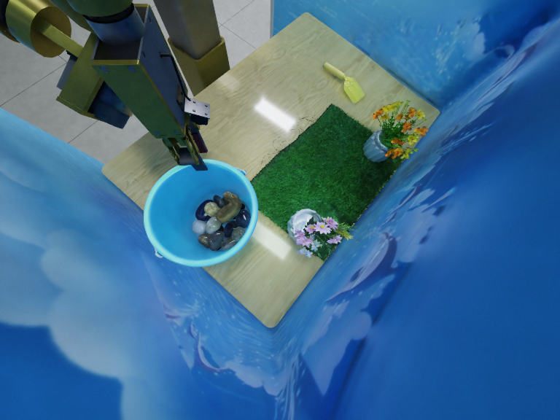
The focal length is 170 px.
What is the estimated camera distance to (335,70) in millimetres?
643

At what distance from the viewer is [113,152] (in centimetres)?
130.1

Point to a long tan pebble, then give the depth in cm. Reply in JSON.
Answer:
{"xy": [235, 208], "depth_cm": 46.7}

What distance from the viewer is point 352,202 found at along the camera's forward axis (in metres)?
0.556

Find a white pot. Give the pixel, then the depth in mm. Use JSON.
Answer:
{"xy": [302, 233], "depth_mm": 397}

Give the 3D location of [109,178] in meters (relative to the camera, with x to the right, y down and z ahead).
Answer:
(-0.508, -0.094, 0.515)

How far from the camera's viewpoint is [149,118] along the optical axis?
20.8 centimetres

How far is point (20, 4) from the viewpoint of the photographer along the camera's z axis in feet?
0.734

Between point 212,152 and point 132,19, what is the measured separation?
1.362ft

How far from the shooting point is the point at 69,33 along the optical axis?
0.936 ft

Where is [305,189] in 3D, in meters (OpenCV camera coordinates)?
(0.080, -0.066, 0.555)

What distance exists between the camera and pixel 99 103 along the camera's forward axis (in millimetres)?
282

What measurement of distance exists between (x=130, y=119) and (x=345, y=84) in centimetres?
162.4

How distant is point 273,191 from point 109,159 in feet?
4.875

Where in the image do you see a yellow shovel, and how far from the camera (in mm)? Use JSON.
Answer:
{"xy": [357, 94], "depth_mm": 639}

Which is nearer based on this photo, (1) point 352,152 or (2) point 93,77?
(2) point 93,77

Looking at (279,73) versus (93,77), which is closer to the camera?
(93,77)

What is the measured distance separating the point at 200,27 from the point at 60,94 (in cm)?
47.1

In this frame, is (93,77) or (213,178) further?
(213,178)

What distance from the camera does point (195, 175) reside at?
397 mm
